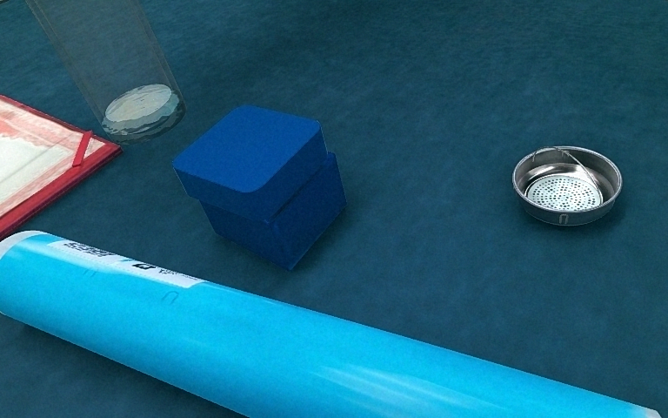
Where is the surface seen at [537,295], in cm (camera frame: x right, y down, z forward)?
(9.3, 4.0, 24.2)

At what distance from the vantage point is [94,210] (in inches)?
14.13

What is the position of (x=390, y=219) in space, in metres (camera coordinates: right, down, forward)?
(0.031, 0.006, 0.297)

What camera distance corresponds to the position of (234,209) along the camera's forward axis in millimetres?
263

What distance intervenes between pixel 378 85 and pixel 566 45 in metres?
0.14

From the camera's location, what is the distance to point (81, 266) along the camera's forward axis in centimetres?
24.9

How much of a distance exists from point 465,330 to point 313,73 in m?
0.27

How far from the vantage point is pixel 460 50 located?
415 millimetres

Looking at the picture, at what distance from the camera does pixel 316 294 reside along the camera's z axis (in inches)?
10.55

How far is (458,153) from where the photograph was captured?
32.6 cm

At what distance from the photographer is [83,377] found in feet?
0.85

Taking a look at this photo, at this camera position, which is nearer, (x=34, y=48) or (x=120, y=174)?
(x=120, y=174)

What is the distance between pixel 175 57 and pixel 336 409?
428 mm

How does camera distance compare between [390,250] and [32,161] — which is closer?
[390,250]

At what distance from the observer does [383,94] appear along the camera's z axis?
0.39 metres
